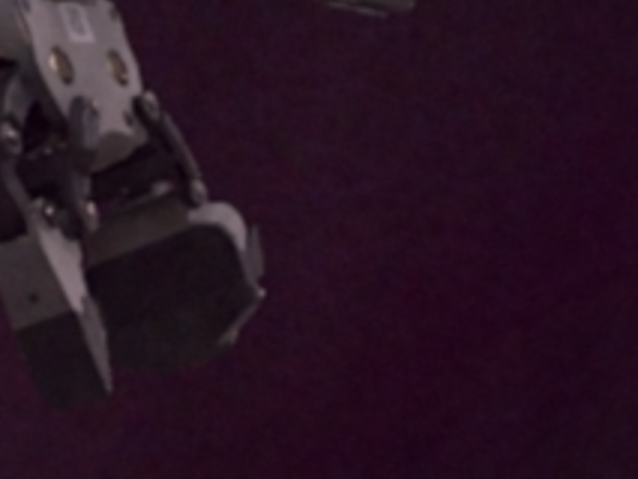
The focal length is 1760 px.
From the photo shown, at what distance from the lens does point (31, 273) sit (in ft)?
1.611

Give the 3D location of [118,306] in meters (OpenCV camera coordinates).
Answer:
(-0.066, 0.022, 0.573)

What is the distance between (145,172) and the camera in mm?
559

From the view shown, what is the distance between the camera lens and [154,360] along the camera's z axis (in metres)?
0.575

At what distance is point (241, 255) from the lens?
0.562 metres

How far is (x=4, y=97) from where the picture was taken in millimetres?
493

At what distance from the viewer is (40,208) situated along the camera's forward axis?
491mm

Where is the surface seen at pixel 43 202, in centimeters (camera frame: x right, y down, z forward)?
(-7.8, -1.1, 49.2)

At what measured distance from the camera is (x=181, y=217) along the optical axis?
1.843 ft

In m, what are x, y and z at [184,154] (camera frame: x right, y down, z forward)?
(-0.043, -0.027, 0.559)

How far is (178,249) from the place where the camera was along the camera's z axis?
56.6 centimetres

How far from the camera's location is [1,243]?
1.633ft
